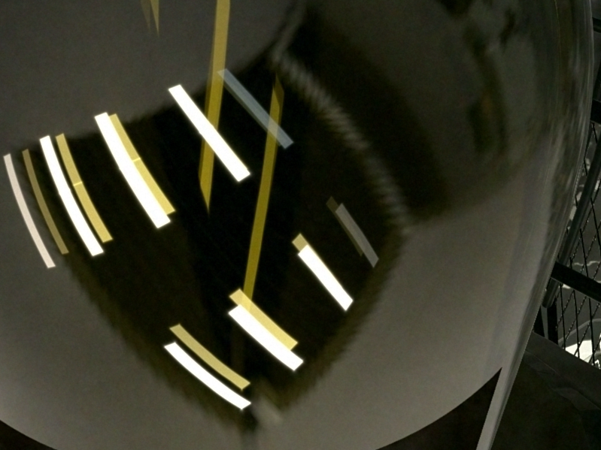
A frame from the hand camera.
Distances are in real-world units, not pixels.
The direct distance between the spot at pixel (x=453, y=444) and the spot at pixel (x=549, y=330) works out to 0.227 m.
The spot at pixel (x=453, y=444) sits 0.086 m from the camera.
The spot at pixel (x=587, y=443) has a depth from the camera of 0.092 m.
